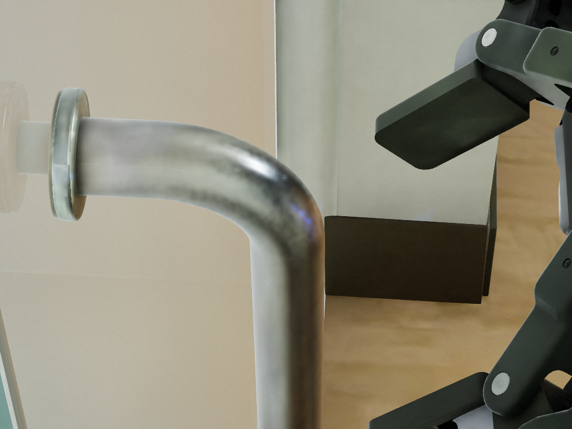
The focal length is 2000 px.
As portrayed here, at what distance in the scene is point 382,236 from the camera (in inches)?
67.93

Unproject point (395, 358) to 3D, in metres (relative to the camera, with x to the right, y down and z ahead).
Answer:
(0.097, 0.127, 1.762)

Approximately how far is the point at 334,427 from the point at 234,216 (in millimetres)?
1267

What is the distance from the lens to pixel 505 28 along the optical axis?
49.7cm

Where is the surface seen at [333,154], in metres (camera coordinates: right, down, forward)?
(0.039, -0.049, 1.639)

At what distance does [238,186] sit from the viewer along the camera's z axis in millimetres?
464

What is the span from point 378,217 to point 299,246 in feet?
4.036

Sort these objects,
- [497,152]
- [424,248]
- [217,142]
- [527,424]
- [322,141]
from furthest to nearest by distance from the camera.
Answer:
[497,152], [424,248], [322,141], [217,142], [527,424]

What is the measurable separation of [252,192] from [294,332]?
6.0cm

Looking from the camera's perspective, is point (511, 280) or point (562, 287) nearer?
point (562, 287)

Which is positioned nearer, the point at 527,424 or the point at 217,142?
the point at 527,424

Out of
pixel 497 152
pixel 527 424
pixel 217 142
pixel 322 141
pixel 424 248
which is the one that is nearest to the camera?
pixel 527 424

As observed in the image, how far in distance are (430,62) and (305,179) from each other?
0.184 metres

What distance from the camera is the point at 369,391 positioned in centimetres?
174.3

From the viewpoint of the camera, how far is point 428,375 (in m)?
1.752

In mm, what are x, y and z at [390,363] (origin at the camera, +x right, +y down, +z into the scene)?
(92, 131, 1759)

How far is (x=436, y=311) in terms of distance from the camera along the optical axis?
5.872 feet

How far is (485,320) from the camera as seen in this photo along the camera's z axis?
1.785m

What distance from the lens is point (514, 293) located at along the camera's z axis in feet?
5.908

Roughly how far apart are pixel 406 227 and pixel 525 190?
196mm

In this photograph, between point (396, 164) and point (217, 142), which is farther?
point (396, 164)

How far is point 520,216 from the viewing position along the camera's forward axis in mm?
1849

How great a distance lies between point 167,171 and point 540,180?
1.438 metres
